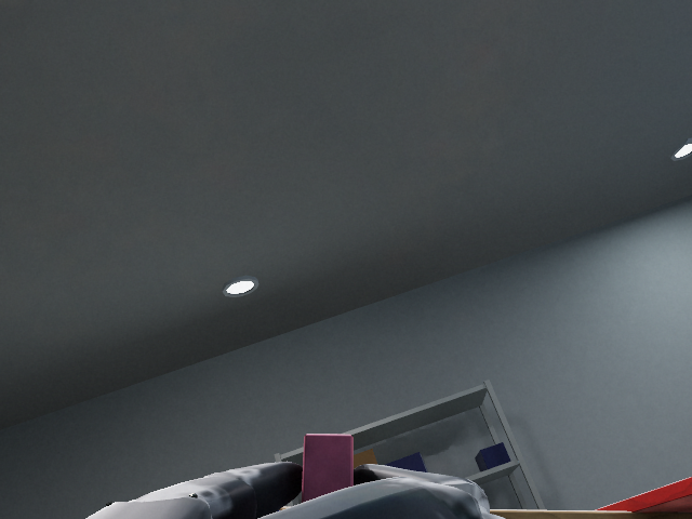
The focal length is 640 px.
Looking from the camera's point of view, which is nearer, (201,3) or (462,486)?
(462,486)

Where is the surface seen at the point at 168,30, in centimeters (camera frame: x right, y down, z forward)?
(-53.8, -69.2, 194.6)

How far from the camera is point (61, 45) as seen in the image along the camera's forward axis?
187.5 cm

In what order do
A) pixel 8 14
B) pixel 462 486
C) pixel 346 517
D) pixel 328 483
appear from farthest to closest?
1. pixel 8 14
2. pixel 328 483
3. pixel 462 486
4. pixel 346 517

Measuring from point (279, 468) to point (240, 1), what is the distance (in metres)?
1.960

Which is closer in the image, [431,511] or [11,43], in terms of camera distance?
[431,511]

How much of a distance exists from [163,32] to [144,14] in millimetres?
88

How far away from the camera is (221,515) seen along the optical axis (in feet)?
0.541

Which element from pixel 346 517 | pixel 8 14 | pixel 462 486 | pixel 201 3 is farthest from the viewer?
pixel 201 3

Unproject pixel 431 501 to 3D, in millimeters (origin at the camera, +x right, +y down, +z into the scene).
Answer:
(17, 47, 125)

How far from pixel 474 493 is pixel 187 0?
1.966m

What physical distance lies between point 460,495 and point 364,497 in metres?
0.020

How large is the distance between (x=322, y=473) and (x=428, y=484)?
0.066 meters

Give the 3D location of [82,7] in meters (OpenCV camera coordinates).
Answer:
(-0.733, -0.703, 1.790)

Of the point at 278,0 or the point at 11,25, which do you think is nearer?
the point at 11,25

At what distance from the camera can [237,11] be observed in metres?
1.963

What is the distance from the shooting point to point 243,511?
0.565 feet

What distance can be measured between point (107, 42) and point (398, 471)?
2004 mm

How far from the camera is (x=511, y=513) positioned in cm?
20.6

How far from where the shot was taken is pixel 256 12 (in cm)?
198.9

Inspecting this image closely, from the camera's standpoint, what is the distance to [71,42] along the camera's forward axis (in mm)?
1877

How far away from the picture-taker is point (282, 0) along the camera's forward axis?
6.499 ft

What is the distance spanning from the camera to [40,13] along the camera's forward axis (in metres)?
1.767
